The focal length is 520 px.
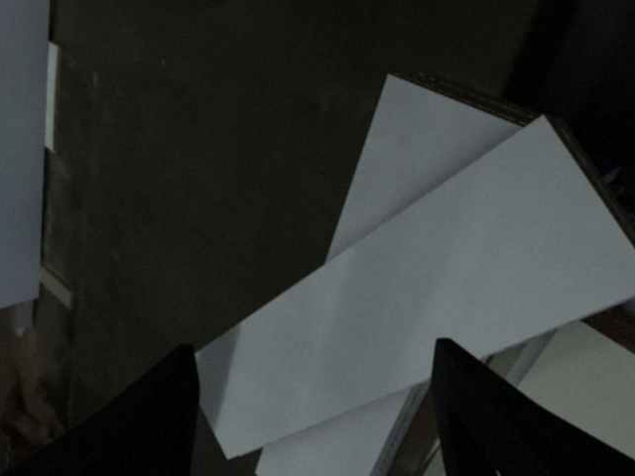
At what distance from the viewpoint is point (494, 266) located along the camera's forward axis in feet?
1.274

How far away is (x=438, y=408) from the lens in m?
0.111

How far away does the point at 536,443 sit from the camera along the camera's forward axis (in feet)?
0.223

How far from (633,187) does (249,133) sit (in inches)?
34.09

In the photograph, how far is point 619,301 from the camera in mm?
358

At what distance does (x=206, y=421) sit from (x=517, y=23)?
53.07 inches

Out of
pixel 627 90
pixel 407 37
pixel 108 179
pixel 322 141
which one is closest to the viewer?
pixel 627 90

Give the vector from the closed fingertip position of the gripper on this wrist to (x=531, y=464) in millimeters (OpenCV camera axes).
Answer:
(28, 2, -48)

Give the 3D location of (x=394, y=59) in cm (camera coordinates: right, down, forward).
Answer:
(14.6, -34.0, 99.2)

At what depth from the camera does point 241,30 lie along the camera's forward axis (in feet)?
3.938

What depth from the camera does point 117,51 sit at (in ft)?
4.878

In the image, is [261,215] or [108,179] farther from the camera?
[108,179]

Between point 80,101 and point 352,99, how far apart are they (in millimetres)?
1018

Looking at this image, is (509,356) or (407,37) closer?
(509,356)

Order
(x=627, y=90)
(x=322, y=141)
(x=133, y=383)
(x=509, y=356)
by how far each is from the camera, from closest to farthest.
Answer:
1. (x=133, y=383)
2. (x=509, y=356)
3. (x=627, y=90)
4. (x=322, y=141)

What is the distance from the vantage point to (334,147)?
1.113 m

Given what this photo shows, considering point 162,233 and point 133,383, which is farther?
point 162,233

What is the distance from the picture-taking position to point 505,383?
8.7 centimetres

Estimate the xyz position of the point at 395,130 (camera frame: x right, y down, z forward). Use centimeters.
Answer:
(6.7, -9.3, 45.0)

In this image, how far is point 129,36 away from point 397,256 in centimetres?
129.8

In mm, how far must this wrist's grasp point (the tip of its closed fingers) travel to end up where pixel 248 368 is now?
484

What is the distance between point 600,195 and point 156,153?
4.331 ft

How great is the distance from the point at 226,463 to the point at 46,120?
4.171 ft

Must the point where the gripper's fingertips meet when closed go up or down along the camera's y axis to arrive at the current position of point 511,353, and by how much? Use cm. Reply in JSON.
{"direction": "down", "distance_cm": 9.3}

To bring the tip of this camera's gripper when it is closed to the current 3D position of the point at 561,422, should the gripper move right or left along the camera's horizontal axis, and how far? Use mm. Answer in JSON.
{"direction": "right", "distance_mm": 35}

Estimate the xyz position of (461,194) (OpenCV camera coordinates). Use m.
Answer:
(0.108, -0.032, 0.392)

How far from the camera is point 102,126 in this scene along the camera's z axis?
5.266 feet
